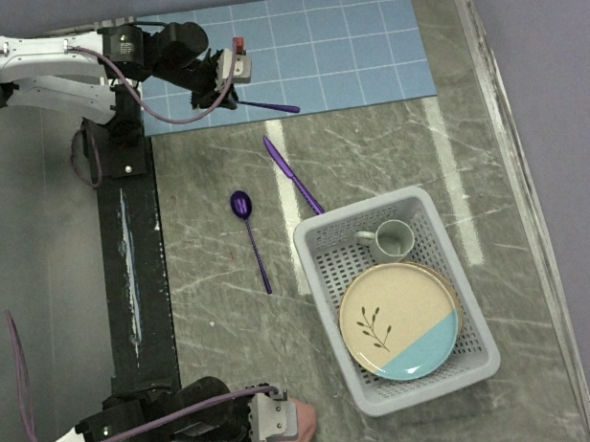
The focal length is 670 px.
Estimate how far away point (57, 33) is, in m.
1.520
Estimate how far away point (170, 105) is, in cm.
144.5
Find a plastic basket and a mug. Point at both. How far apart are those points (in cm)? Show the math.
Plastic basket: at (374, 394), depth ≈ 118.9 cm
Mug: at (386, 250), depth ≈ 131.8 cm
Difference in the image plane ≈ 25.0 cm
Depth difference = 131.8 - 118.9 = 12.9 cm
Straight-line distance = √(difference in the image plane² + depth difference²) = √(25.0² + 12.9²) = 28.1 cm
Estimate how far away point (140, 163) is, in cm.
138.6
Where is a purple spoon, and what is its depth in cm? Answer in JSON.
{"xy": [241, 208], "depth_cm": 136.4}
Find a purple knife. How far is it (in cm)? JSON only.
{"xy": [316, 208], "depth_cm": 135.6}
